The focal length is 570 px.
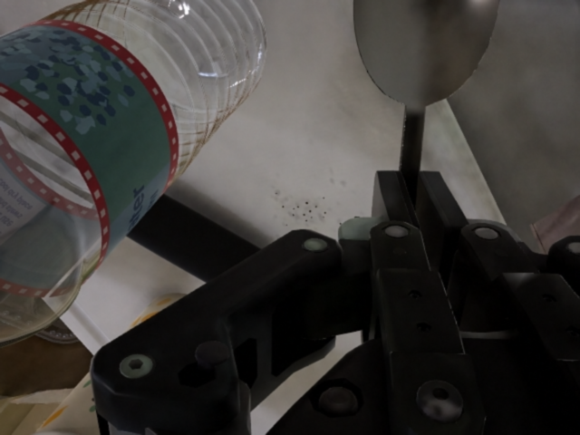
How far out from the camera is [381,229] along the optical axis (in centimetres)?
12.7

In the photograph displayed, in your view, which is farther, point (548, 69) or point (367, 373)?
point (548, 69)

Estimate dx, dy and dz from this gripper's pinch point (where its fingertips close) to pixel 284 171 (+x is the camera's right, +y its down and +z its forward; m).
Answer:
(-0.037, -0.017, 0.102)

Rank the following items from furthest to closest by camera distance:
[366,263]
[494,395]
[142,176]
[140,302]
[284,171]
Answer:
1. [140,302]
2. [284,171]
3. [142,176]
4. [366,263]
5. [494,395]

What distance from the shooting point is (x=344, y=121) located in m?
0.251

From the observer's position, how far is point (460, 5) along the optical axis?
155 millimetres

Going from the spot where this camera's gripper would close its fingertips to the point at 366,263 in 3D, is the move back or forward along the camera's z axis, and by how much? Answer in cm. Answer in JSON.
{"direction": "back", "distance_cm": 4.7}

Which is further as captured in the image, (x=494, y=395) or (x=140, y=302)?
(x=140, y=302)

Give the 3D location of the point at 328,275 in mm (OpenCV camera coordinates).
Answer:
(8, 12, 118)

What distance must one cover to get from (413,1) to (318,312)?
9.3cm

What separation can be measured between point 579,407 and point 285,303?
63mm

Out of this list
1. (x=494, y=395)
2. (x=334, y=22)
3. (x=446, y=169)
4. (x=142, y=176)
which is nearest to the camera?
(x=494, y=395)

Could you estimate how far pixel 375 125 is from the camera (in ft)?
0.815

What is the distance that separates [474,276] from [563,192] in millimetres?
198

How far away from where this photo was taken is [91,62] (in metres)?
0.142

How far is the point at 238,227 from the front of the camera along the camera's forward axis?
0.986 feet

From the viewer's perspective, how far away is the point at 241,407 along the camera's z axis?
3.50 inches

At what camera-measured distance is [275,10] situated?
9.16 inches

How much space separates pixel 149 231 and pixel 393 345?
21.1 centimetres

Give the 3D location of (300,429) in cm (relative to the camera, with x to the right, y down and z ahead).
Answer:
(0.1, 3.0, 8.0)

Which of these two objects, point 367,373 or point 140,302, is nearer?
point 367,373

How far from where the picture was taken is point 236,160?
0.278 m

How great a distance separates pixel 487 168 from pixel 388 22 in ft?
0.504

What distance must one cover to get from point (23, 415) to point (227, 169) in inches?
56.37

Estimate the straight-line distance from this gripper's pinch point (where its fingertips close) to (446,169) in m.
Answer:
0.090

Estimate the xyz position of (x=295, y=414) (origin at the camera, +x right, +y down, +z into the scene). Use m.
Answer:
(0.001, 0.029, 0.083)

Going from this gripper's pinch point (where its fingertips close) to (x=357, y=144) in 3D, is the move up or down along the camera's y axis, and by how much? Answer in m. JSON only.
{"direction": "up", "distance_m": 0.028}
